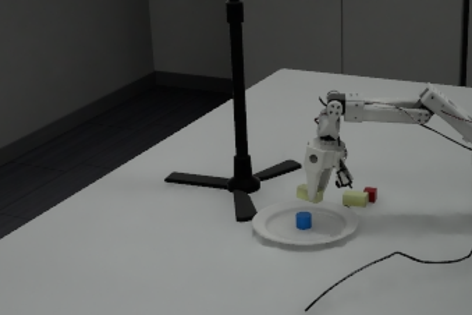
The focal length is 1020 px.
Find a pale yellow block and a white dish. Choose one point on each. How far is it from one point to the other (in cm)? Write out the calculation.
Pale yellow block: at (362, 197), depth ~ 171.1 cm
White dish: at (283, 219), depth ~ 168.9 cm
Gap across the image ~ 14.0 cm
Depth gap = 171.1 - 168.9 = 2.2 cm
Total distance = sqrt(gap across the image**2 + depth gap**2) = sqrt(14.0**2 + 2.2**2) = 14.2 cm
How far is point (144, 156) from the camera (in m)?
2.00
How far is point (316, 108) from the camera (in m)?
2.21
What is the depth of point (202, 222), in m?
1.70
